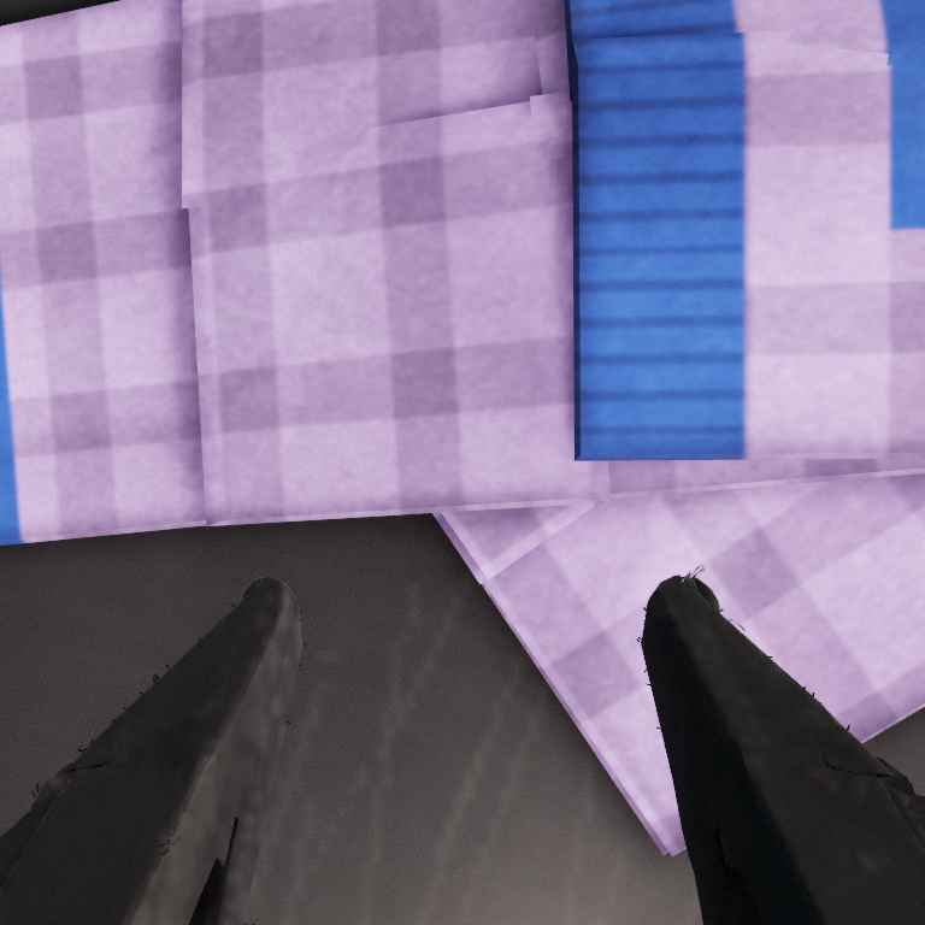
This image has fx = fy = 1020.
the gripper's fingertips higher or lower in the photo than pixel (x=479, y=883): higher
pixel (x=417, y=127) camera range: 0.215 m
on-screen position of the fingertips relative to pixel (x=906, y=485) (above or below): below
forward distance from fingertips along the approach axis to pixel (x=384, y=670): 0.062 m
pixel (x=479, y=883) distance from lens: 0.232 m
